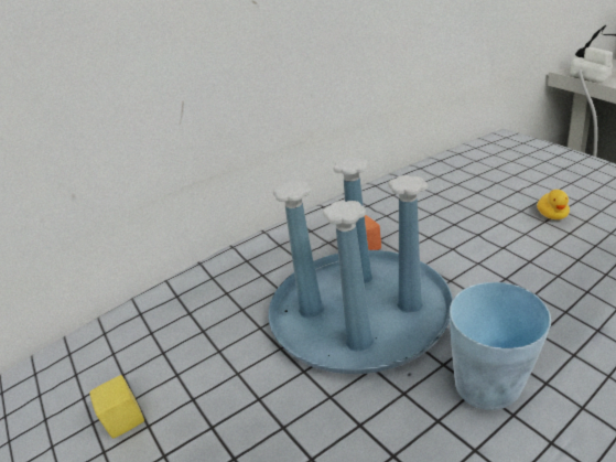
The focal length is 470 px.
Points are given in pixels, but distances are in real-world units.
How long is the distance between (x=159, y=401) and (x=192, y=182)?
25.9cm

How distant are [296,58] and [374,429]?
0.442 meters

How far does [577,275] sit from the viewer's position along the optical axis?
0.461 m

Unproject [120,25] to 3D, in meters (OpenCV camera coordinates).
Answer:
(-0.196, -0.213, 0.432)

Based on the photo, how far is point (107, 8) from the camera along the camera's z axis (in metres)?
0.417

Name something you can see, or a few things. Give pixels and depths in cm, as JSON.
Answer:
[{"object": "white power strip", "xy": [595, 68], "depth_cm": 81.3}, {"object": "blue cup stand", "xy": [343, 334], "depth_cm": 43.1}, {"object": "yellow cube", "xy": [121, 407], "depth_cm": 35.7}]

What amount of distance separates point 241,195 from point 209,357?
0.757ft

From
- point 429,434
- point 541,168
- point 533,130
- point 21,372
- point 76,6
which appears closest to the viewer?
point 429,434

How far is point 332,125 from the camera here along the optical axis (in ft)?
2.105

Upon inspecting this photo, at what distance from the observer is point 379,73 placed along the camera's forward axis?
2.149 ft

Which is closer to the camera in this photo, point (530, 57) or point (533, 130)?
point (530, 57)

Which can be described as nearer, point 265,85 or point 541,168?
point 265,85

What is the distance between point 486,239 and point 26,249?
52.9 cm

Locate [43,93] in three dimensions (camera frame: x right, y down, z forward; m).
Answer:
(-0.265, -0.143, 0.410)

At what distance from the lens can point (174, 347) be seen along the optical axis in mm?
454

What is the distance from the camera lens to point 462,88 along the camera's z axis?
2.532 ft

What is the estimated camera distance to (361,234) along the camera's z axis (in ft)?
1.531

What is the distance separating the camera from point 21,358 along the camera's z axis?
18.65 inches
